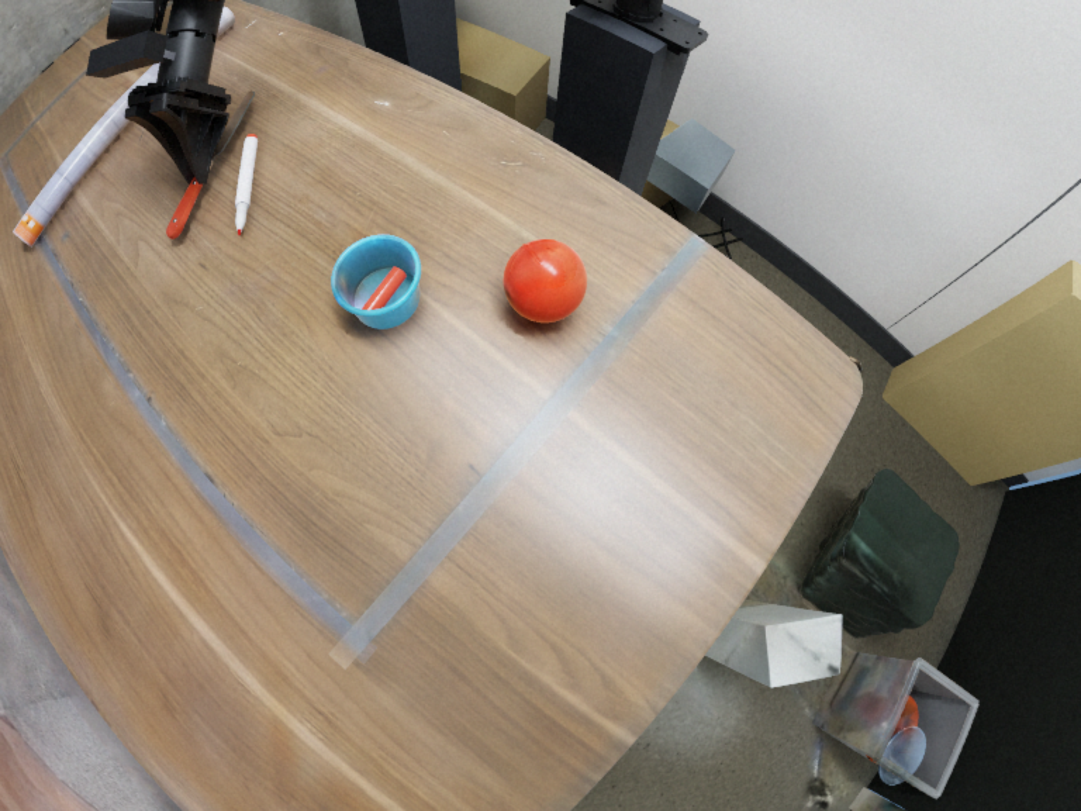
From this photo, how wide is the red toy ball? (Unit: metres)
roughly 0.064 m
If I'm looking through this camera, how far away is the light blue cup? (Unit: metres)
Depth: 0.409 m.
